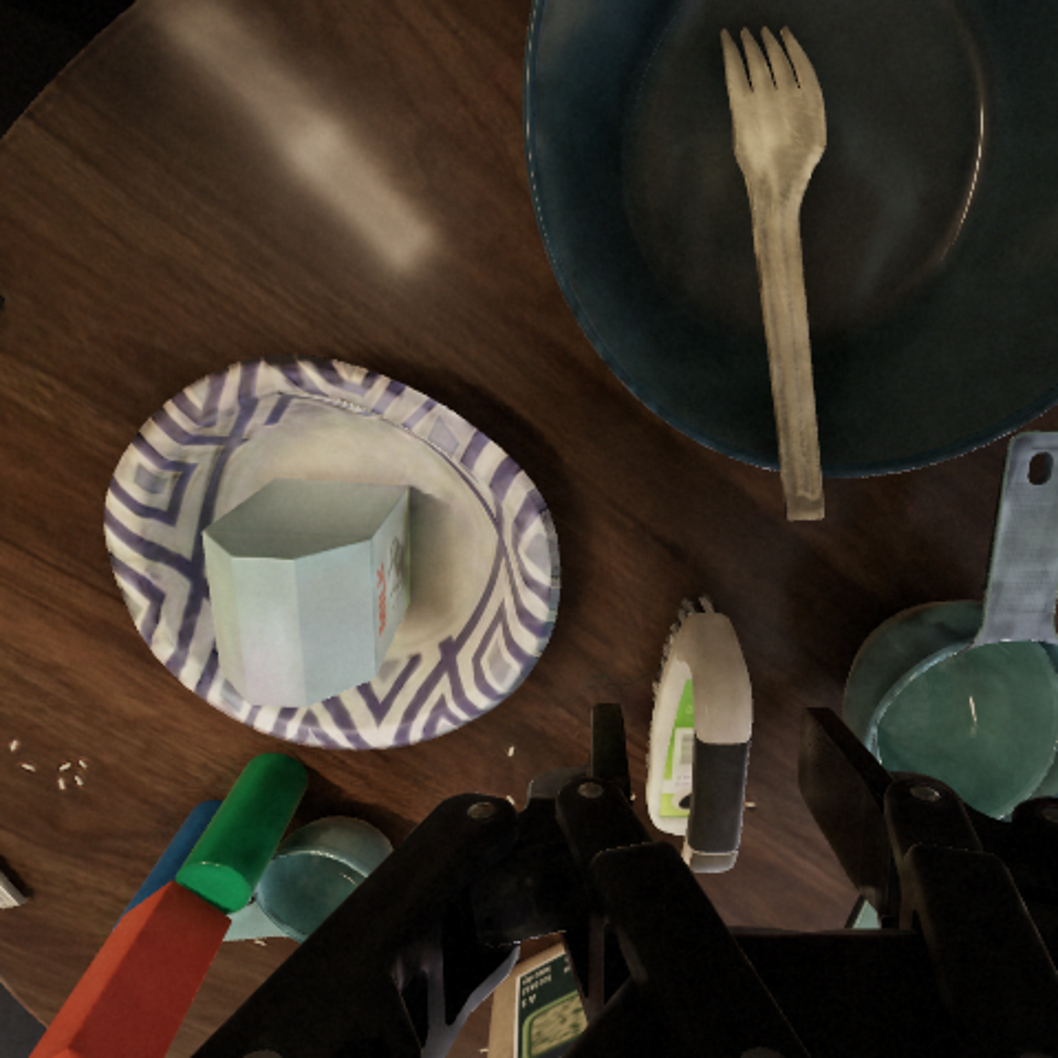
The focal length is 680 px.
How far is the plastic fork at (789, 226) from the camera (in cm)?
19.9
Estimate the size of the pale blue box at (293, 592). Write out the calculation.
Real size ≈ 7.3 cm
Endpoints: (209, 592), (409, 592)
Apparent size = 409 - 209 = 200 px
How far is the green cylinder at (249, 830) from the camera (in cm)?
27.2
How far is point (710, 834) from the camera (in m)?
0.243
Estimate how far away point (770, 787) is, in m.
0.323
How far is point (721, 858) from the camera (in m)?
0.250
